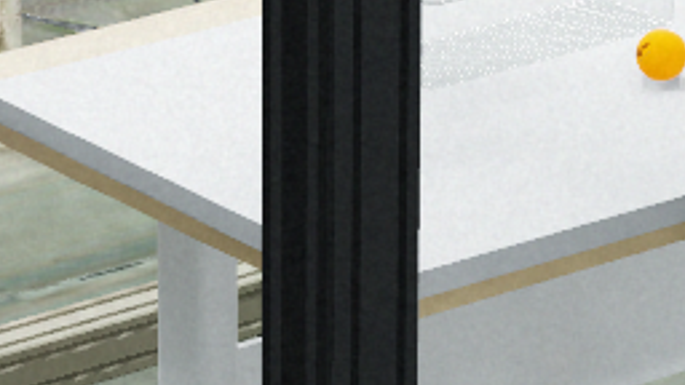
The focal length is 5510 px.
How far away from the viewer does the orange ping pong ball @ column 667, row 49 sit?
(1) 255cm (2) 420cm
2
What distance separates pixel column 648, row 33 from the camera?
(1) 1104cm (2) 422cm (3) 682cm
2
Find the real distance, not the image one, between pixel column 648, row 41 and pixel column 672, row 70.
3cm
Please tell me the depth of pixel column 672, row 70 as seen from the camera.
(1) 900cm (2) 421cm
2
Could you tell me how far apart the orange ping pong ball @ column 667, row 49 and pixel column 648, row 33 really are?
2cm
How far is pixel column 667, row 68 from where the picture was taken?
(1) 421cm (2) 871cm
1
